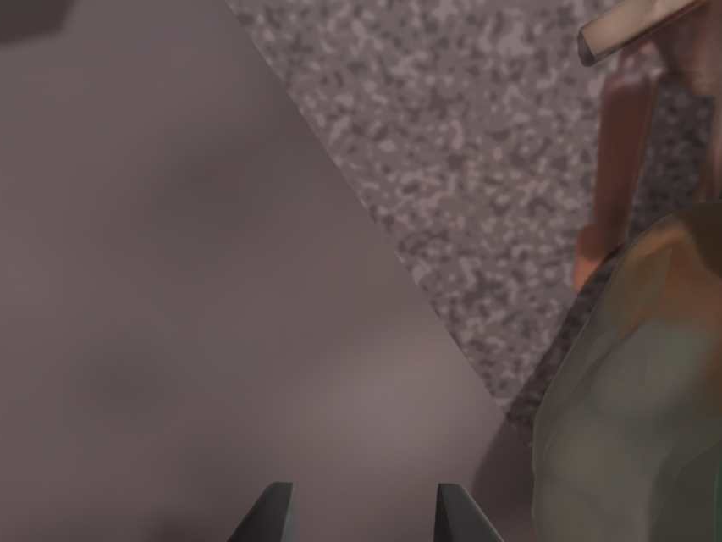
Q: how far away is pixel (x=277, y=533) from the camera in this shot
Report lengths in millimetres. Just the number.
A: 90
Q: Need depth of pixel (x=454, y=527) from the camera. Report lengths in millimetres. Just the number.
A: 91
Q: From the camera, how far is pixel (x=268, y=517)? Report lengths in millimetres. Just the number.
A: 94
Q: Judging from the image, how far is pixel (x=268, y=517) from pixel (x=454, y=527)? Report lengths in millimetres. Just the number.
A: 21
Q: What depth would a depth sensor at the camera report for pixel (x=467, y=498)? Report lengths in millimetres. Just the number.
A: 100
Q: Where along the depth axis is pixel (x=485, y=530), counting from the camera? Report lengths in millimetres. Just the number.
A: 91
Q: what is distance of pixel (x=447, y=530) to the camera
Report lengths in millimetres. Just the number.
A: 93
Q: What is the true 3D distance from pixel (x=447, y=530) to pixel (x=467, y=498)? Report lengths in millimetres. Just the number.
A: 7
